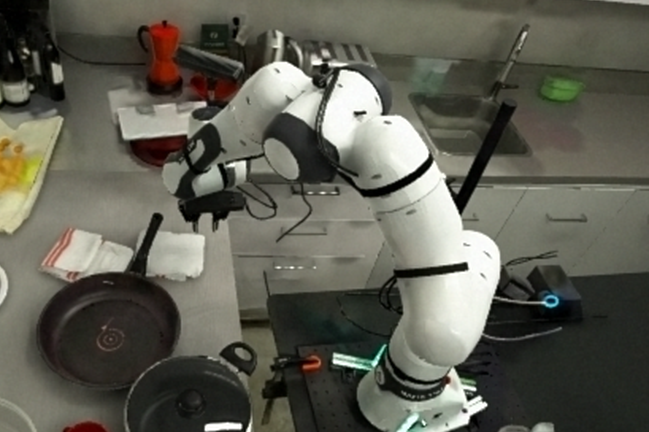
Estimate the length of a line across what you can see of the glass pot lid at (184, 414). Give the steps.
Actual size ≈ 24.9 cm
Edges: (124, 414), (253, 414)
Size in the image = 253 - 124 = 129 px
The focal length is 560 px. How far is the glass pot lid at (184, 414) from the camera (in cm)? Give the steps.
Distance from the camera = focal length · actual size / size in the image = 560 · 24.9 / 129 = 108.1 cm
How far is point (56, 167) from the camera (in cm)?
165.9
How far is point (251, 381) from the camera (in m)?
2.304
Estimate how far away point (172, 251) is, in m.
1.474
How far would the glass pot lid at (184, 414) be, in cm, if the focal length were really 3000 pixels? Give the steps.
Distance from the camera = focal length · actual size / size in the image = 3000 · 24.9 / 129 = 579.1 cm
